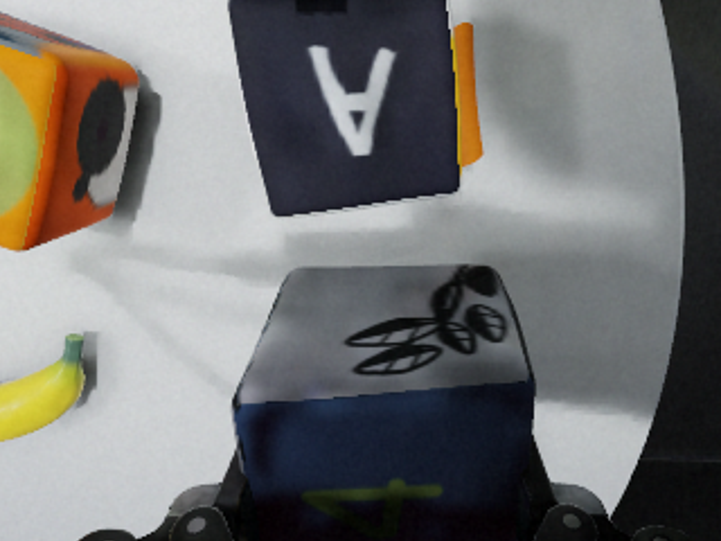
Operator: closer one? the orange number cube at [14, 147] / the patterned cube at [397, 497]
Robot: Checking the orange number cube at [14, 147] against the patterned cube at [397, 497], the one with less depth is the patterned cube.
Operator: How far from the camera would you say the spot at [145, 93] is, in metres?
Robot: Measured from the camera, the spot at [145, 93] is 0.269 metres away.
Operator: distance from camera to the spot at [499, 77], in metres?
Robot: The camera sees the spot at [499, 77] at a depth of 0.254 metres.
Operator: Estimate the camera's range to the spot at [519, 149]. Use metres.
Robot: As far as I can tell, the spot at [519, 149] is 0.265 metres from the camera.
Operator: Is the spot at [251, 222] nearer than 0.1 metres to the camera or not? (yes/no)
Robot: no
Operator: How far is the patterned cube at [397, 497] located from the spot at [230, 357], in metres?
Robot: The estimated distance from the spot at [230, 357] to the patterned cube at [397, 497] is 0.212 metres.
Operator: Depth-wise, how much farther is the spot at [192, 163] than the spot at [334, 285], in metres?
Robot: Behind the spot at [334, 285], at a greater camera distance, sits the spot at [192, 163], by 0.108 metres.
